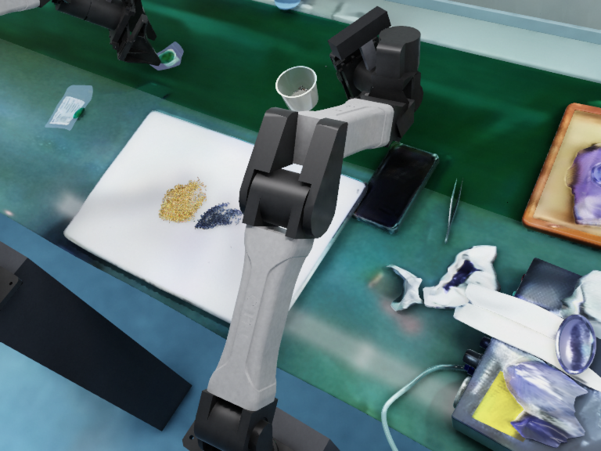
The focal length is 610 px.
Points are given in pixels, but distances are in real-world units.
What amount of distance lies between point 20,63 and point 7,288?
23.24 inches

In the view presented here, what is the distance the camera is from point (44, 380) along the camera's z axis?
179.3 centimetres

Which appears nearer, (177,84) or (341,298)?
(341,298)

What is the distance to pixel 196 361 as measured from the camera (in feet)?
5.604

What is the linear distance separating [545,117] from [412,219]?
26.9 centimetres

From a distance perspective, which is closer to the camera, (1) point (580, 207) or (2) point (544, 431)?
(2) point (544, 431)

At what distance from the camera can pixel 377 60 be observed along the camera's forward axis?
835 millimetres

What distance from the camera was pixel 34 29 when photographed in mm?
1410

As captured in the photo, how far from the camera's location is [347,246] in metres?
0.913

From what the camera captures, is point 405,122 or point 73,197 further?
point 73,197

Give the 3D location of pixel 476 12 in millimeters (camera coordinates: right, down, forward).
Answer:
(307, -372, 1067)

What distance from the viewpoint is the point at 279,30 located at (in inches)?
47.35

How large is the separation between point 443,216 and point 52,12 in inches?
42.13

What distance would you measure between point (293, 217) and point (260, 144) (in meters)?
0.090

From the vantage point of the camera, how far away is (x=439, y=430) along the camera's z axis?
0.748 m

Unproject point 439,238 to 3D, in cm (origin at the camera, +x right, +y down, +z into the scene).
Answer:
(20.1, 1.9, 88.4)

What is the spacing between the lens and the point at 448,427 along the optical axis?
74.7cm
